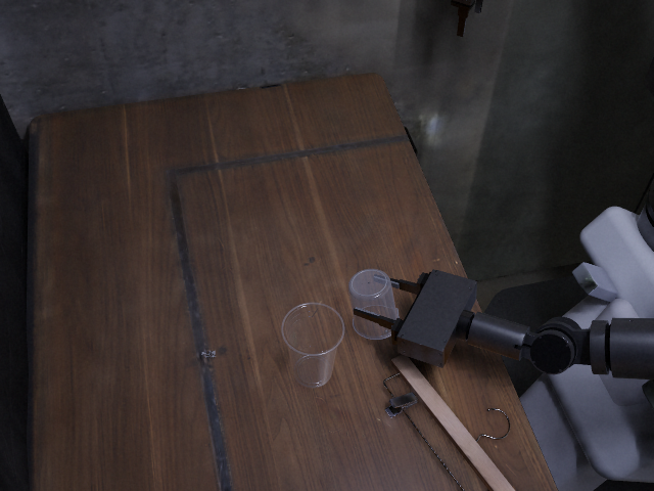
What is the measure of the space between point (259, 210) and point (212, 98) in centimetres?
33.9

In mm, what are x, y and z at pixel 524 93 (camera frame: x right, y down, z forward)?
(477, -366, 1885)

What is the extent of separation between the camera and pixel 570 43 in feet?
5.899

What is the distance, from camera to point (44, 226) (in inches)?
56.25

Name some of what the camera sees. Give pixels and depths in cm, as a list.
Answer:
- wooden bar (428,401): 120.2 cm
- clear container (316,323): 120.9 cm

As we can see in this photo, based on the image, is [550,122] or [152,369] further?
[550,122]

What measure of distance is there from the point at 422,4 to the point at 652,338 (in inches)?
34.36

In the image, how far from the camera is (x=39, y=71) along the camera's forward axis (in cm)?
154.7

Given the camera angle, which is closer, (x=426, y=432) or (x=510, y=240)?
(x=426, y=432)

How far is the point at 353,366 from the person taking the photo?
1.254 meters

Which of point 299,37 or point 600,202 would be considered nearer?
point 299,37

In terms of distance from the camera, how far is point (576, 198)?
224.1cm

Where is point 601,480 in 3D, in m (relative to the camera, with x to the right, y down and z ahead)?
(0.556, 0.475, 1.584)

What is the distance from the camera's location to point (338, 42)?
1.654 m

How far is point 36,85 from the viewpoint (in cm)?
157.0

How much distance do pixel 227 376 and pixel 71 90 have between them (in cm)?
73.3

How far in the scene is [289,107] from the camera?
1.652 m

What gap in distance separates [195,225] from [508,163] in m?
0.968
